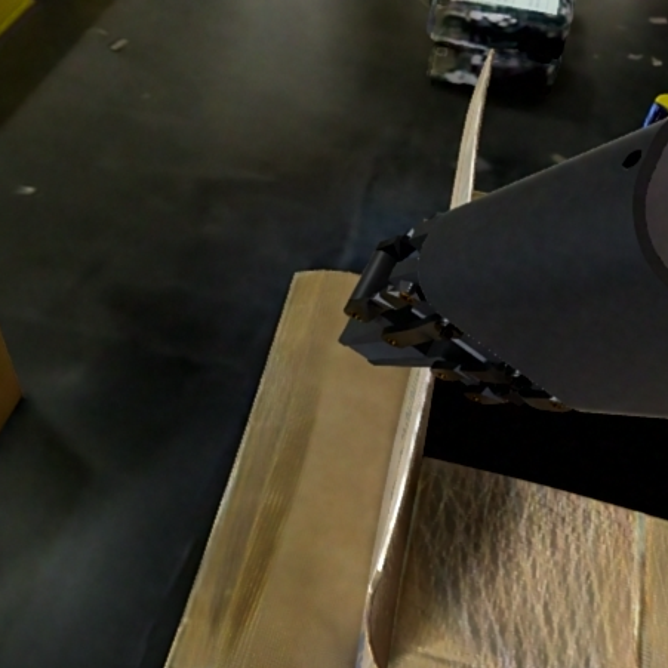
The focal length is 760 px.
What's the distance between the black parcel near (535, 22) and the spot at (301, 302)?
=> ~530 mm
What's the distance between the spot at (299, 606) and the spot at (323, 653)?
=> ~38 mm
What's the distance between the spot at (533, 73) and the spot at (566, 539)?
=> ~799 mm
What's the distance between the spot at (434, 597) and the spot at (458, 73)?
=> ~839 mm
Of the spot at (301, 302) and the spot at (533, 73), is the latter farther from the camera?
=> yes
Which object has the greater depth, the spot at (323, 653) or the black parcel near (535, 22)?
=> the black parcel near (535, 22)
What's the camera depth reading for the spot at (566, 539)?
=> ~475 mm
